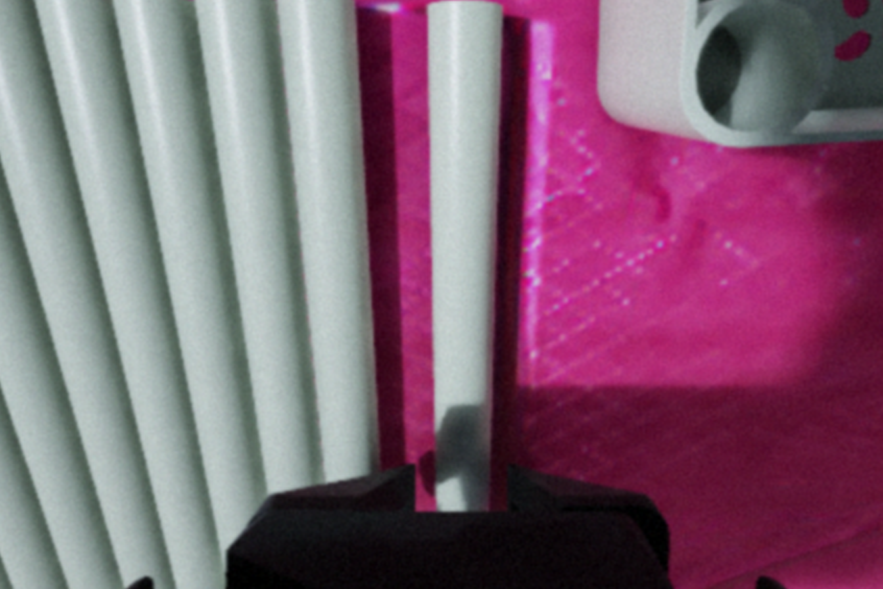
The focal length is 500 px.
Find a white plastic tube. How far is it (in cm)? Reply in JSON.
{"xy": [449, 38], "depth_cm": 11.2}
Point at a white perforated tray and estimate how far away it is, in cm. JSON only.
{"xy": [769, 46], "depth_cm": 9.3}
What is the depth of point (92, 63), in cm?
11.4
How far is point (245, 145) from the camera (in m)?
0.119
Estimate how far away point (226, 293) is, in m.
0.136
